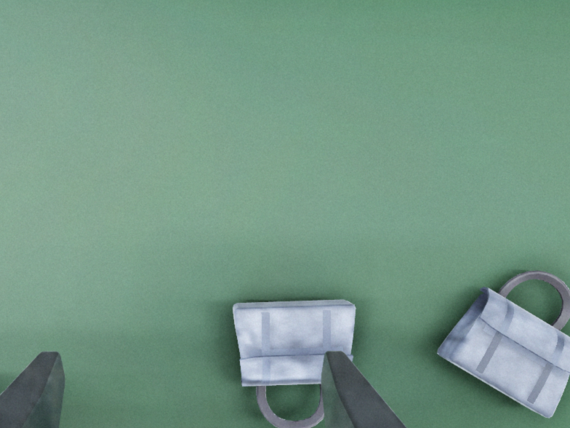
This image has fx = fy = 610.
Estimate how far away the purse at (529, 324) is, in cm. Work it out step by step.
Real size ≈ 5.2 cm
Edges: (492, 387), (557, 277)
Size in pixels = √((557 - 492)² + (387 - 277)²) = 128 px
Depth = focal length · real size / size in pixels = 610 · 5.2 / 128 = 24.8 cm
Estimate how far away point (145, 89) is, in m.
0.240
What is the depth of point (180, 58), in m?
0.239
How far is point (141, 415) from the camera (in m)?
0.247
